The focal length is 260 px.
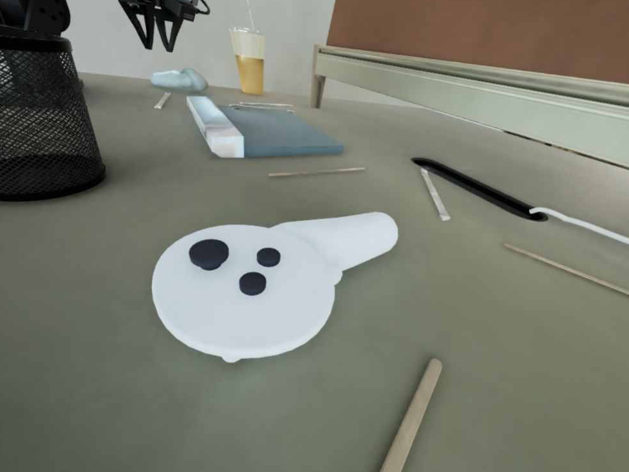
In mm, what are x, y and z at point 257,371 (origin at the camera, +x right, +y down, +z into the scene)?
(-25, 60, 114)

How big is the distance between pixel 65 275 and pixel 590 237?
465 millimetres

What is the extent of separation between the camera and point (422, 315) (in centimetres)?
15.4

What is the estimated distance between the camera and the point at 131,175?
24.4 cm

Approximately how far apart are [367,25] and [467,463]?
0.629 metres

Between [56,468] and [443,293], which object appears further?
[443,293]

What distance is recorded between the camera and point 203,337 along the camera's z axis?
84 millimetres

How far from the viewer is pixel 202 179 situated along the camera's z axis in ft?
0.851

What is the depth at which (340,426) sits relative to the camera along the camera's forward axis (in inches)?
3.99

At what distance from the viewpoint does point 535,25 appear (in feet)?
0.920

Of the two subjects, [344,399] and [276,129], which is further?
[276,129]

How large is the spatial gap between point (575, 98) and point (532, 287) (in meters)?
0.203

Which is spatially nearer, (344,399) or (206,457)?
(206,457)

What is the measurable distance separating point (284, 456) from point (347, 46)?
67.1 centimetres

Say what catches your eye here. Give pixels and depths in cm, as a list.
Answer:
- white cable (561, 217): 29.1 cm
- blue-grey rectangular slab (226, 141): 30.5 cm
- wooden stirrer (416, 408): 10.9 cm
- black mesh cup (22, 177): 21.1 cm
- pale blue handheld controller (190, 79): 58.8 cm

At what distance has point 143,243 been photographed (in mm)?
171

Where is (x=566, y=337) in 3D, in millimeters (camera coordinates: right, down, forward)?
(156, 63, 157)

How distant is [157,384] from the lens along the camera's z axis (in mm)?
104
